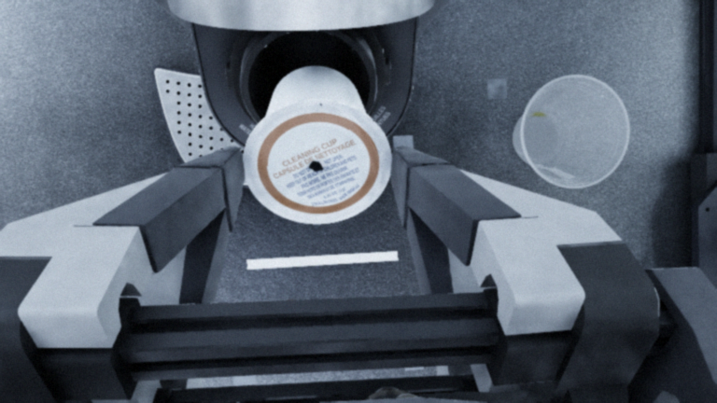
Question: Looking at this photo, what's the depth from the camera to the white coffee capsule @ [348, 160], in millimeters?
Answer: 169 millimeters

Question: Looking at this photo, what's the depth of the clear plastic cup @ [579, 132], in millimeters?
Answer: 477 millimeters

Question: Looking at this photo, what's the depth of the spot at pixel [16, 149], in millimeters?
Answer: 458 millimeters

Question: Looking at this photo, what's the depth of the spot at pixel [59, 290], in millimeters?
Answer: 77 millimeters

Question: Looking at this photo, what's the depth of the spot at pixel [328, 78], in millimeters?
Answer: 181 millimeters

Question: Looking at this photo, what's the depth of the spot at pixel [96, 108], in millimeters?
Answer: 462 millimeters

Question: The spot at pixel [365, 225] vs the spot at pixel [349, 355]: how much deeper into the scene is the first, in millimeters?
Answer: 395 millimeters

